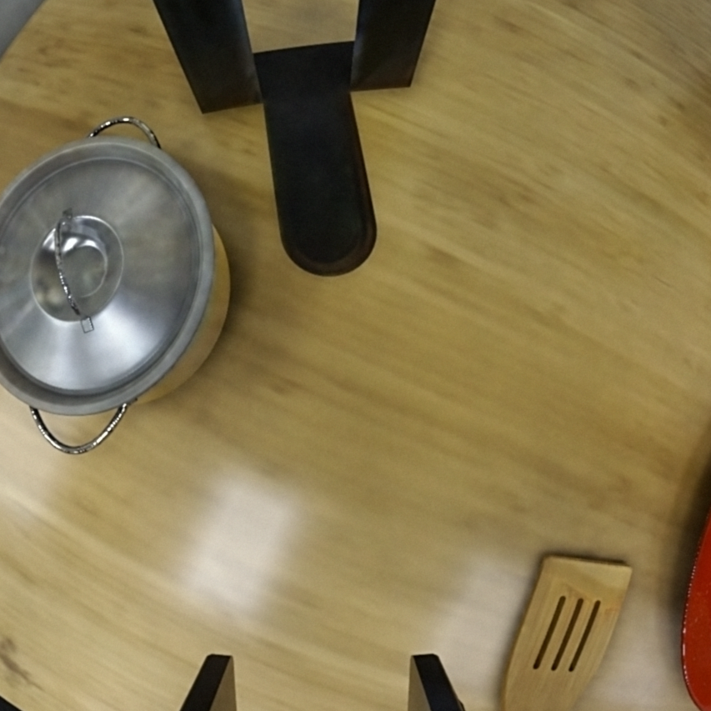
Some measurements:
### From this vantage point, how far off is the wooden spatula at (x=578, y=644)? Report lengths in inches.
8.9

### the spot at pixel (x=177, y=320) further than 10 inches from cam
True or false?
False.

### Estimate how far from the lens the spot at pixel (x=212, y=488) is. Report lengths in inches.
9.1

### how far the metal pot at (x=187, y=364) from the silver pot lid at (x=109, y=314)
Report lengths in inches.
1.6

